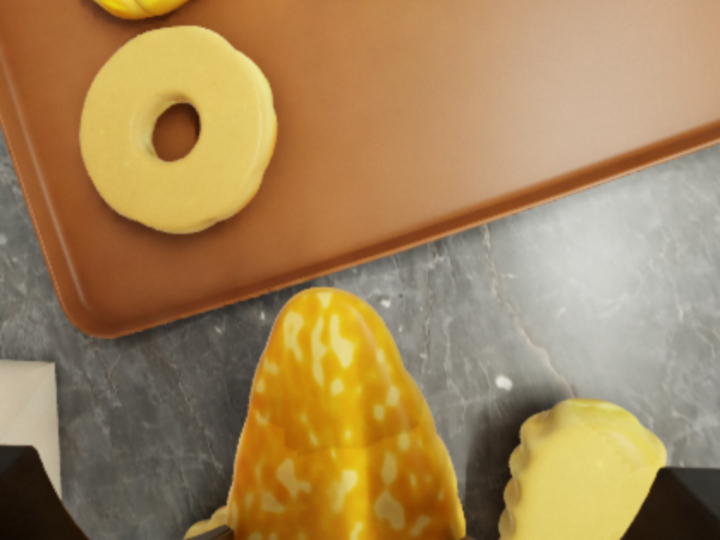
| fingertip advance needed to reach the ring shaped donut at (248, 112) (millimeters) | 94 |
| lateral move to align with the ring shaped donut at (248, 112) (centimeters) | 4.8 to the left |
